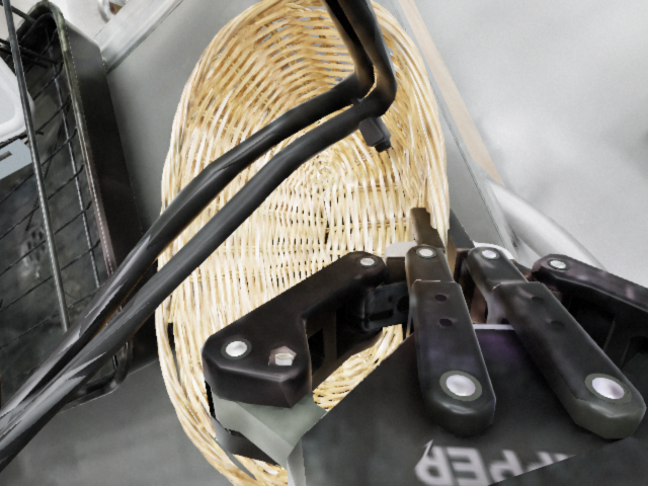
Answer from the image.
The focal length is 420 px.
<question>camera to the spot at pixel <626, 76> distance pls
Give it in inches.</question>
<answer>Around 34.6 inches.</answer>
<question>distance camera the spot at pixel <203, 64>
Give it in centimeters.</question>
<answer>Maybe 21.9 centimeters.</answer>
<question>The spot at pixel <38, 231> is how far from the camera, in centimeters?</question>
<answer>Depth: 37.3 centimeters.</answer>
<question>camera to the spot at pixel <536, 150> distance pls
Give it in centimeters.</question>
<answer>96.3 centimeters or so.</answer>
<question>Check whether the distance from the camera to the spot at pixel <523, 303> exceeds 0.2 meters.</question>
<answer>no</answer>
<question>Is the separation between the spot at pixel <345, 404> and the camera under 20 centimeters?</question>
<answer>yes</answer>
